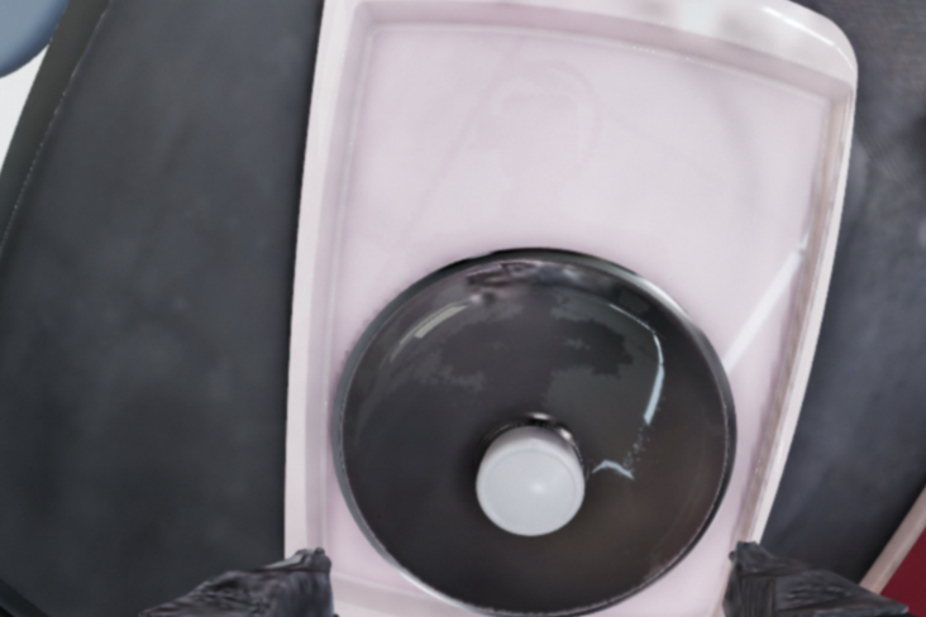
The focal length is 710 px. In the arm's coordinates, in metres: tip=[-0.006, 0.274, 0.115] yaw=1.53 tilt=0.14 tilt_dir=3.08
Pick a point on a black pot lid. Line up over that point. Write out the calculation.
Black pot lid: pixel (519, 397)
Spot straight below the gripper: (534, 378)
Error right in the picture ~ -0.004 m
Error up in the picture ~ -0.006 m
Picture right, in the arm's axes = (cos(yaw), sin(yaw)) = (cos(1.53), sin(1.53)) = (0.041, 0.999)
Picture up, in the arm's axes = (-sin(yaw), cos(yaw)) = (-0.999, 0.041)
Move = error right * picture right + error up * picture up = -0.004 * (0.041, 0.999) + (-0.006) * (-0.999, 0.041) = (0.006, -0.004) m
Target = tip + move = (-0.006, 0.274) + (0.006, -0.004) = (0.000, 0.270) m
Distance to move = sqrt(0.006**2 + (-0.004)**2) = 0.007 m
Already lined up (within 0.02 m)? 0.007 < 0.02, so yes
